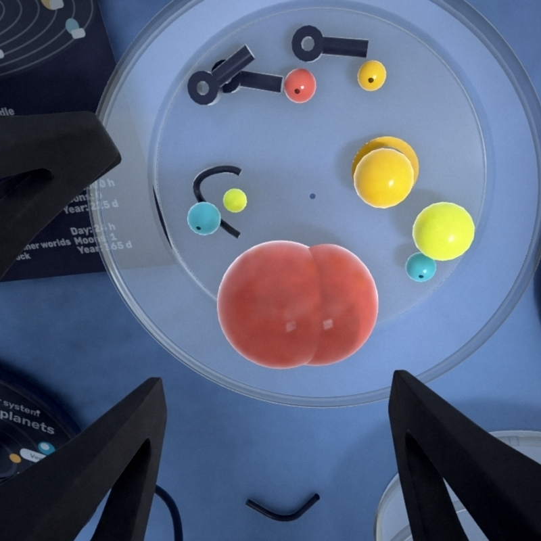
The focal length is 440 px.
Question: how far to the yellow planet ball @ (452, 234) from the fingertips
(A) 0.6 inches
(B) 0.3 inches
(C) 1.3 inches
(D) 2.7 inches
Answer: D

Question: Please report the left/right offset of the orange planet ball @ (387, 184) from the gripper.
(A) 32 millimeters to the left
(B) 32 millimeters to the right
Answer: B

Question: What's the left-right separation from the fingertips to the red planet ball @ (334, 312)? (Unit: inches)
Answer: 0.7 inches to the right.

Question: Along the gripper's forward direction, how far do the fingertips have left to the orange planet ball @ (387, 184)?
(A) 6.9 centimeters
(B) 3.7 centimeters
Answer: B

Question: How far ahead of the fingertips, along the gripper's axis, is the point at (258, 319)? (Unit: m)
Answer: 0.018 meters.

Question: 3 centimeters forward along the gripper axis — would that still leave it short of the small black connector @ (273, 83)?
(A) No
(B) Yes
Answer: B

